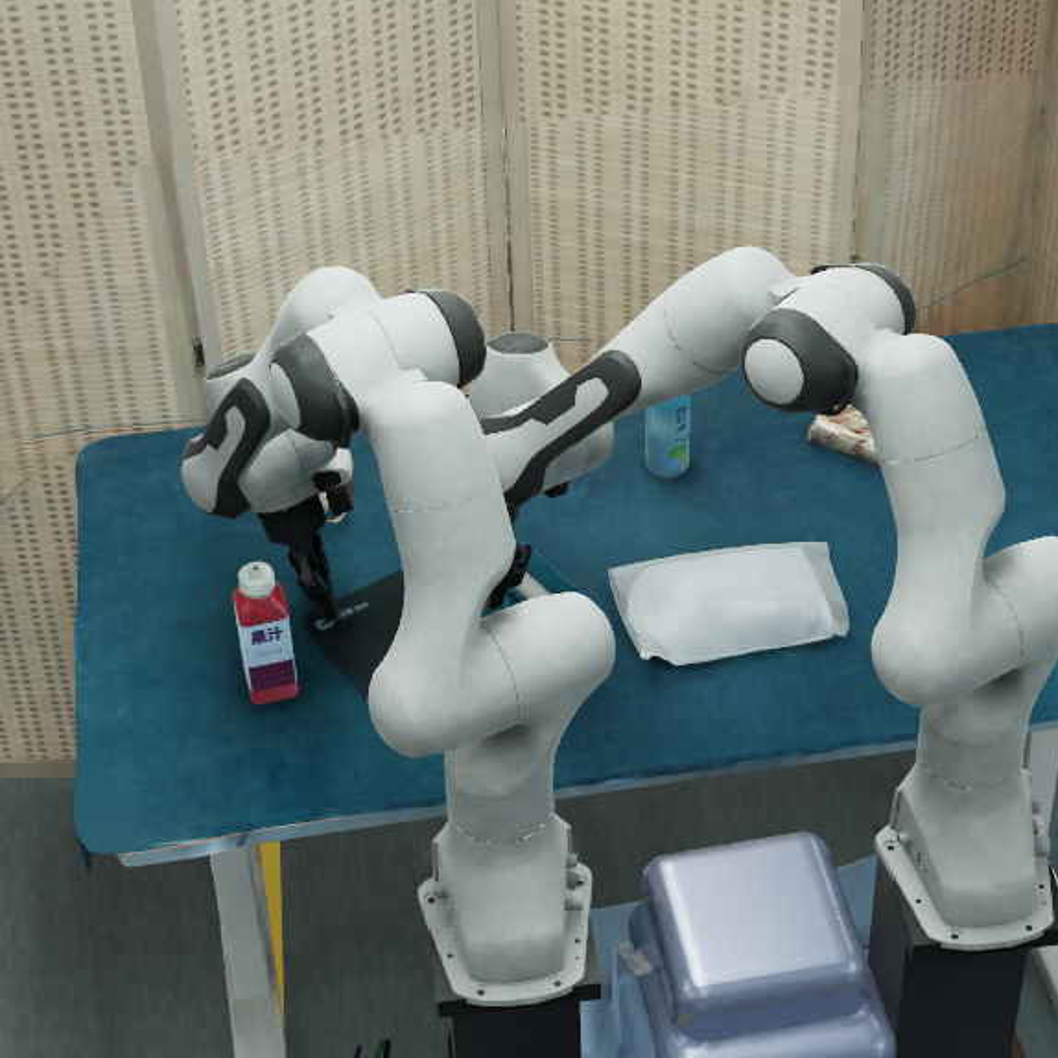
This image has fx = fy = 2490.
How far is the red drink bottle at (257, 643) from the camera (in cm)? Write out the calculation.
True size ≈ 6.1 cm
Opposite edges: (239, 646), (291, 639)
Size in the image = √((291 − 239)² + (646 − 639)²) = 52 px
Distance = focal length × true size ÷ size in the image = 2490 × 6.1 ÷ 52 = 292.1 cm
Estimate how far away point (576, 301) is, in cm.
350.8
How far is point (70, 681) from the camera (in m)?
3.627
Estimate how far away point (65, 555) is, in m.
3.465
